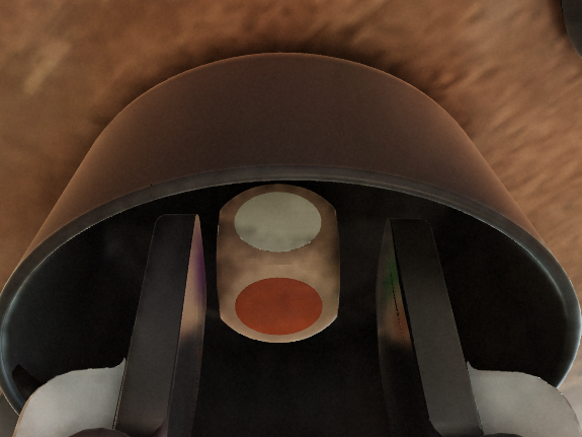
What distance separates the wooden colour die at column 289, row 275 from the camera? (in centimetres) A rough figure will do. 10
Looking at this photo, what's the depth of pixel column 449, row 397? (in centimetres) A rough figure will do. 8
For pixel column 405, row 306 and pixel column 304, row 231, which is farther from the camera? pixel column 304, row 231
what depth is pixel column 558, row 16 at
(in centimetres) A rough figure will do. 10
What distance is pixel column 200, row 271 from the camera at? (in centimetres) A rough figure will do. 10
Can you tell how far pixel column 225, row 359 is from the camera? (in centimetres) A rough figure will do. 14
How far does pixel column 88, row 268 lie from the point of view of this shot? (in centimetres) A rough figure will do. 12
Estimate the distance that separates pixel column 88, row 268 and the wooden colour die at column 289, row 275. (in centimetres) A rough figure will do. 4
